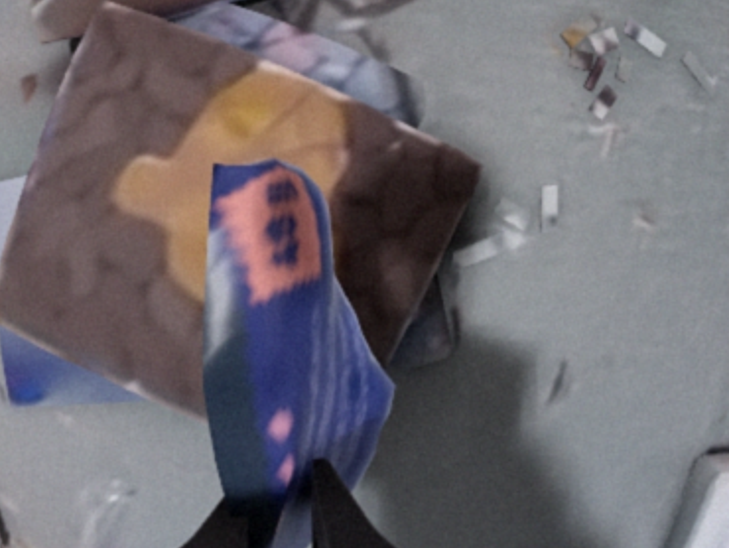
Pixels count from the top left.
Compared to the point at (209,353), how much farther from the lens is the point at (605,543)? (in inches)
My estimate is 6.8 inches.
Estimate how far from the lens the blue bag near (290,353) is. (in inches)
3.2 inches from the camera.
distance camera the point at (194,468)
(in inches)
Somewhere near 9.6 inches.
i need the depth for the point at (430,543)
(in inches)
Maybe 9.8 inches.
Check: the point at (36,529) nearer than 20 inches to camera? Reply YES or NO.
YES.
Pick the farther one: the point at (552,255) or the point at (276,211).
The point at (552,255) sits farther back.
